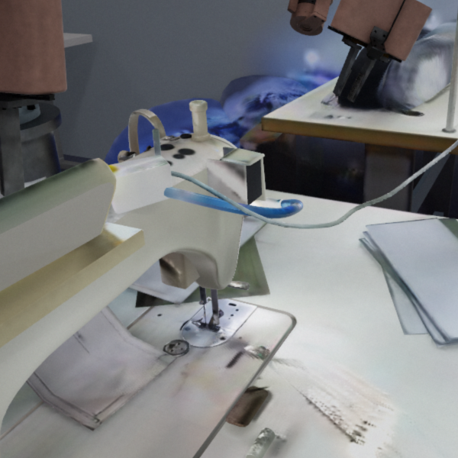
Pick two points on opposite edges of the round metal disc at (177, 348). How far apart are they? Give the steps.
True size ≈ 3.0 cm
Edge pixels: (163, 348), (190, 348)
Size in pixels = 190 - 163 = 27 px
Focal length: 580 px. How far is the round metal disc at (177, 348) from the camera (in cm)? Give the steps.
Distance = focal length × true size / size in pixels = 580 × 3.0 / 27 = 64.4 cm
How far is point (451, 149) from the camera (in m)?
0.547
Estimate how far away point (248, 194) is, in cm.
52.1
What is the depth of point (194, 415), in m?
0.556
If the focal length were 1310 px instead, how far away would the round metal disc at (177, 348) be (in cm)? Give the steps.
Distance = focal length × true size / size in pixels = 1310 × 3.0 / 27 = 145.6 cm
